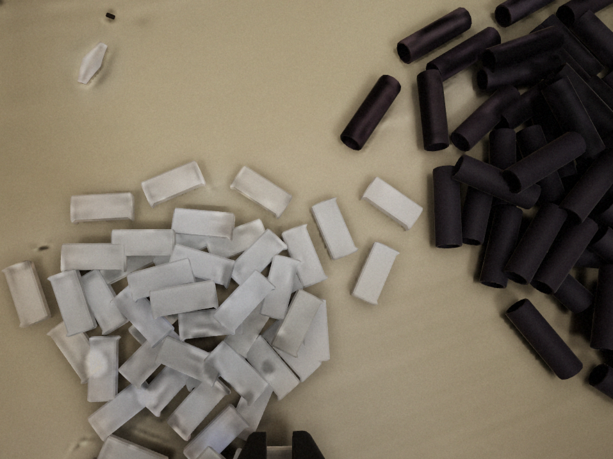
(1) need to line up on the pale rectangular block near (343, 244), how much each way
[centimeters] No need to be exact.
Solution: 2 cm right; 3 cm up
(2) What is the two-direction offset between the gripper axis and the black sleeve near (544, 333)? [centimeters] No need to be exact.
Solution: 6 cm right; 1 cm up
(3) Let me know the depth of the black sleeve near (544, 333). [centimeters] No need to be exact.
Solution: 12 cm
